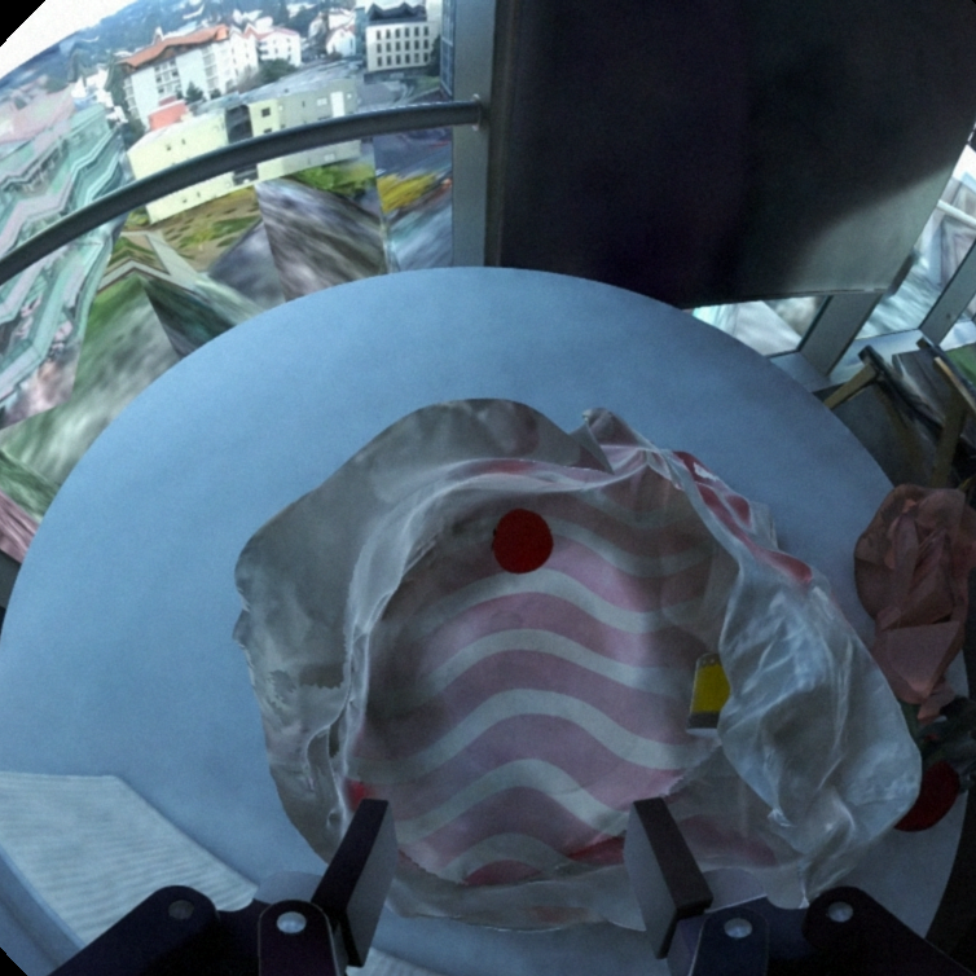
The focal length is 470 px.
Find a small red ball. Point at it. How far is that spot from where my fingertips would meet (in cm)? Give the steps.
Where the fingertips would meet: pixel (510, 824), depth ~ 9.6 cm
Small red ball: pixel (514, 550), depth ~ 30.8 cm
Forward = object depth - fingertip depth = 30.8 - 9.6 = 21.2 cm
Right of the fingertips ~ 0.3 cm
Down from the fingertips ~ -4.5 cm
Straight-line distance = sqrt(forward**2 + right**2 + down**2) = sqrt(21.2**2 + 0.3**2 + (-4.5)**2) = 21.7 cm
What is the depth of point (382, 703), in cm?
28.4
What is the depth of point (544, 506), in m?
0.37
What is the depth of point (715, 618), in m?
0.33
